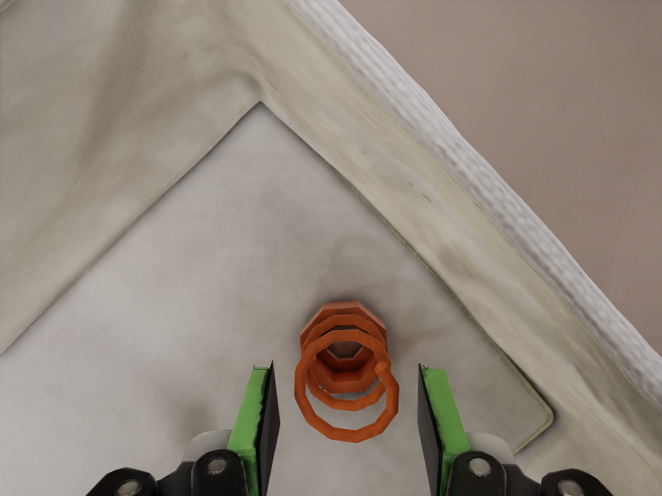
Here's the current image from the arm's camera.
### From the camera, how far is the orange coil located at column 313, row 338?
18.9 cm

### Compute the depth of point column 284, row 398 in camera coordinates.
22.4 cm

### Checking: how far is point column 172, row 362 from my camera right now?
22.4 cm

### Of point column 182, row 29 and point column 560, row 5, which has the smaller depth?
point column 182, row 29

